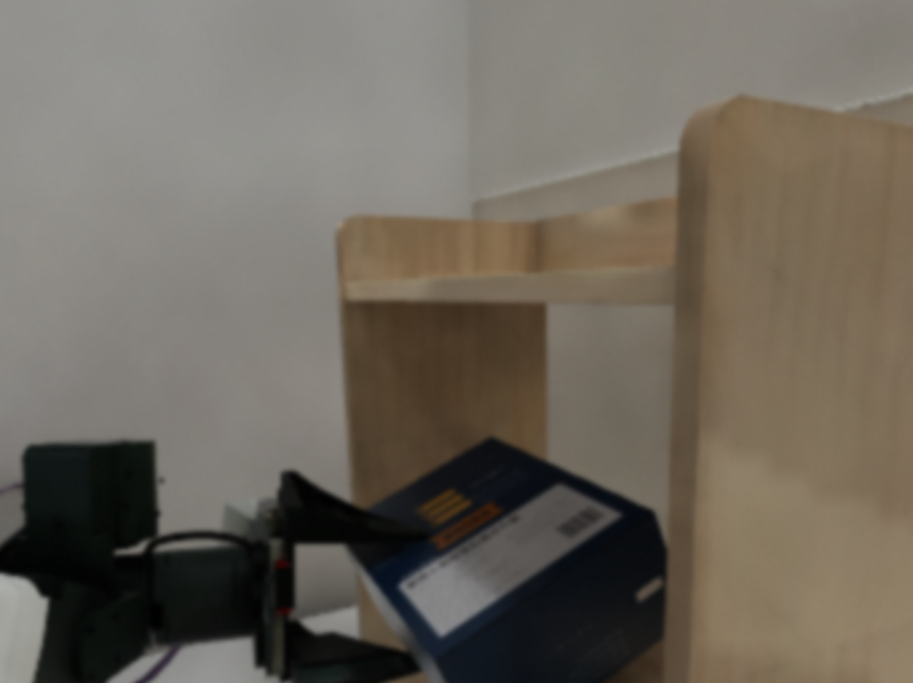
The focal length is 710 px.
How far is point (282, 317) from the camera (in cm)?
91.0
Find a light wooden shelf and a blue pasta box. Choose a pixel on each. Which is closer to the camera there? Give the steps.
Light wooden shelf: pixel (783, 330), depth: about 26.5 cm
Blue pasta box: pixel (579, 563), depth: about 34.9 cm
Depths: 26.5 < 34.9
Closer to the camera: light wooden shelf
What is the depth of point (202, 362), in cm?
86.9
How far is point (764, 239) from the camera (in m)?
0.25
